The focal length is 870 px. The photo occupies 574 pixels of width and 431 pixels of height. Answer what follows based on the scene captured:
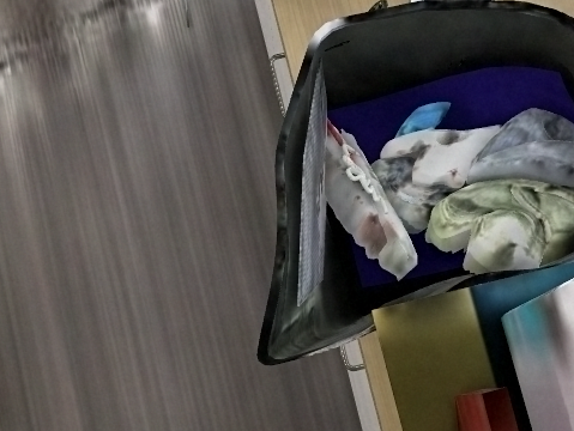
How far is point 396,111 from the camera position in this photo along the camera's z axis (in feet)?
3.314

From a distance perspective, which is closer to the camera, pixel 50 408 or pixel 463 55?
pixel 463 55

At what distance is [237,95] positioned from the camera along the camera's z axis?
2092 millimetres

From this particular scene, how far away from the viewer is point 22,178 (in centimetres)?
207.2

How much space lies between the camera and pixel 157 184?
2.060 meters

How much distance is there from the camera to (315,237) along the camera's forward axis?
0.915 metres

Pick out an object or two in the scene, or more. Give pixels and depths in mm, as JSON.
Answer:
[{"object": "pale green shirt", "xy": [507, 219], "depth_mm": 833}]

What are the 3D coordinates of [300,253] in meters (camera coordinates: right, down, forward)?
(0.013, 0.037, 0.851)

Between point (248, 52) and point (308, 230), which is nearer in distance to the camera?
point (308, 230)

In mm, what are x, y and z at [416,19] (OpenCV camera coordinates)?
(135, -204, 900)

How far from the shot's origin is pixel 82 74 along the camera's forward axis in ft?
6.930

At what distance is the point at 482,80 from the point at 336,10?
314 mm

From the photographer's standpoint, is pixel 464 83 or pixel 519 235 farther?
pixel 464 83

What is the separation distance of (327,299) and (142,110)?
1226 mm

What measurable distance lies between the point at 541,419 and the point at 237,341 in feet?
4.343

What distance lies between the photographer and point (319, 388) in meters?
1.968

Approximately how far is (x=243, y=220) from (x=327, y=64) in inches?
43.53

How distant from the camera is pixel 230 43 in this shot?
83.28 inches
